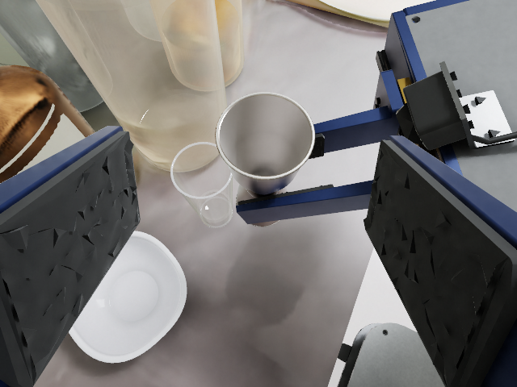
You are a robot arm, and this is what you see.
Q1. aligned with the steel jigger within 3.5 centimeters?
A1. yes

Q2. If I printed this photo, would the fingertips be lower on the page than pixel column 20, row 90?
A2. yes

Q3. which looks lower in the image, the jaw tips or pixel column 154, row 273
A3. pixel column 154, row 273

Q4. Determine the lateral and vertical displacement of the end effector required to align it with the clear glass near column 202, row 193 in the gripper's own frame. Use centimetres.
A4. left: 5.7 centimeters, then down: 10.8 centimeters

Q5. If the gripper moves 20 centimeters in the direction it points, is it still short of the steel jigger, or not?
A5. no

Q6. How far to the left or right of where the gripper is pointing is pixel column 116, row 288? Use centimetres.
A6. left: 13.3 centimeters

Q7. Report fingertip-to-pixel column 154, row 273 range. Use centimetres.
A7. about 26.8 centimeters

